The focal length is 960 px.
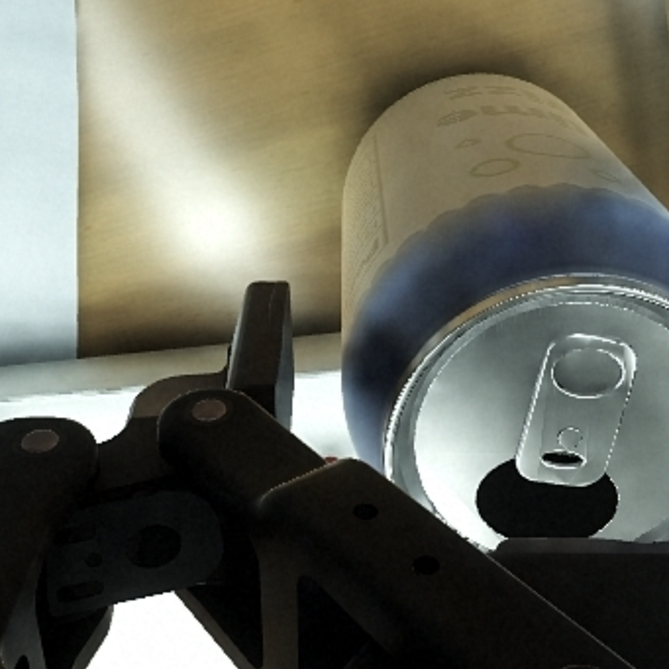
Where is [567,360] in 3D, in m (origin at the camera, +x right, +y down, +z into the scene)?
(0.033, 0.004, 0.135)

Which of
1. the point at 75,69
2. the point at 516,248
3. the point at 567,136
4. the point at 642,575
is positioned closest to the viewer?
the point at 642,575

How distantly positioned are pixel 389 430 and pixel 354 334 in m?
0.020

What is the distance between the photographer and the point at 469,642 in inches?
3.00

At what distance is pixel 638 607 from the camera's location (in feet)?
0.293

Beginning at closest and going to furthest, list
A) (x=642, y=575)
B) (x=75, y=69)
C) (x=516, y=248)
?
(x=642, y=575)
(x=516, y=248)
(x=75, y=69)

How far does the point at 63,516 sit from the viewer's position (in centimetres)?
10.3

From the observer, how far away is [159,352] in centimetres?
26.5

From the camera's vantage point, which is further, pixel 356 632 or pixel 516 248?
pixel 516 248

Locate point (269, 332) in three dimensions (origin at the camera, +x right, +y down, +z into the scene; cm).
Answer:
(-0.9, 0.0, 13.7)

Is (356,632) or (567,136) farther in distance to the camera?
(567,136)

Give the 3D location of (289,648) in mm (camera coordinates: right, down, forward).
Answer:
(-4, 31, 96)

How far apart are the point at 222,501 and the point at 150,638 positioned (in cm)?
22.3

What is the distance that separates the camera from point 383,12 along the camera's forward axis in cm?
22.6

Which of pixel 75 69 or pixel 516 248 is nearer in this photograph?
pixel 516 248

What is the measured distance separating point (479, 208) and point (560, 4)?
108 millimetres

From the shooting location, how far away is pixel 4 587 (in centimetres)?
8.8

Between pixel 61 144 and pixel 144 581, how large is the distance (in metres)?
0.155

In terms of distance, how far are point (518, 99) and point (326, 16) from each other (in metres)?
0.057

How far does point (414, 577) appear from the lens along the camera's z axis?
82 millimetres

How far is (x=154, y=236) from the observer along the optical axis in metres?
0.252

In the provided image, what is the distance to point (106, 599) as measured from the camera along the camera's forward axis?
111mm

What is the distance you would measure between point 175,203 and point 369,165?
0.067 meters
